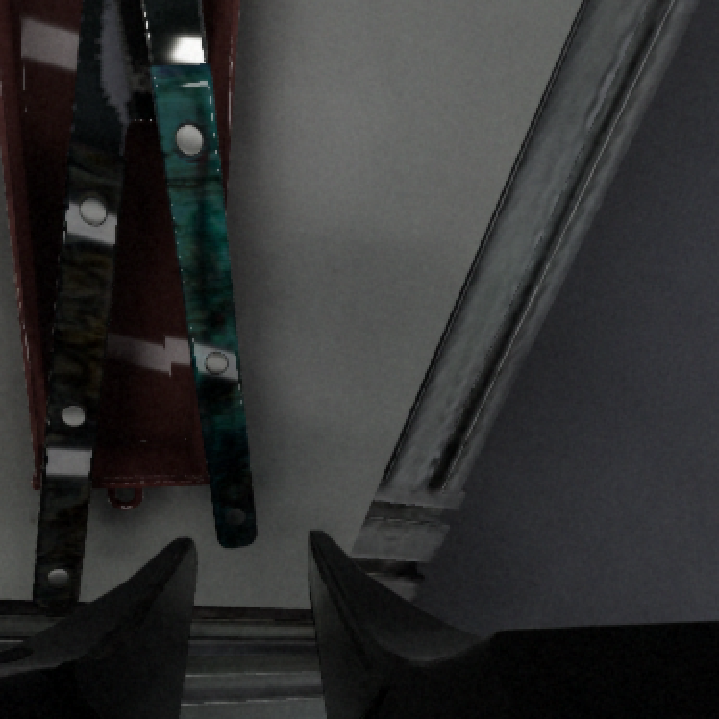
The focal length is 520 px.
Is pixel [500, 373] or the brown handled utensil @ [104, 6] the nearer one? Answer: Should be the brown handled utensil @ [104, 6].
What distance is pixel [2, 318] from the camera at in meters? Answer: It's roughly 0.131 metres from the lens.
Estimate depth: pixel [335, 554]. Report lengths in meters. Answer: 0.113 metres or so.
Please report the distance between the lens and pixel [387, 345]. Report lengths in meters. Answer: Estimated at 0.184 metres.
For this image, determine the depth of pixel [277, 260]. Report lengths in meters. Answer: 0.160 metres from the camera.
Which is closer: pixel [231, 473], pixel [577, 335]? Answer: Pixel [231, 473], it seems.
